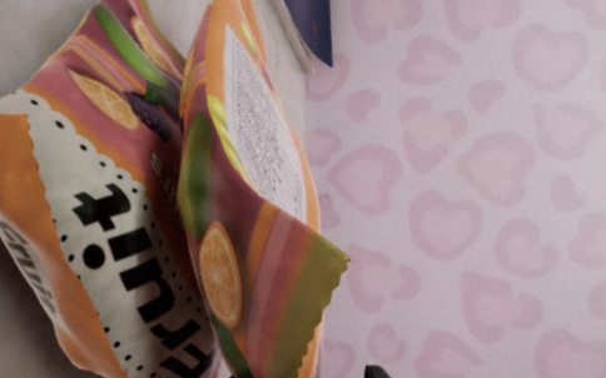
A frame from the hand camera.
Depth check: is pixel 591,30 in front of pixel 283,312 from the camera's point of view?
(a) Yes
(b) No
b
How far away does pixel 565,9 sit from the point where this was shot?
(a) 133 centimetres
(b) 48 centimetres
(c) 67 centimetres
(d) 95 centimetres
b
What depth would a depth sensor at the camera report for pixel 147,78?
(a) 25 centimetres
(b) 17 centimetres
b
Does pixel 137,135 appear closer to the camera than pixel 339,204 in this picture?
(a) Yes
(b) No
a
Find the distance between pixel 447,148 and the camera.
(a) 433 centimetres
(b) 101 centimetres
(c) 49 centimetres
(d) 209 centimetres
c
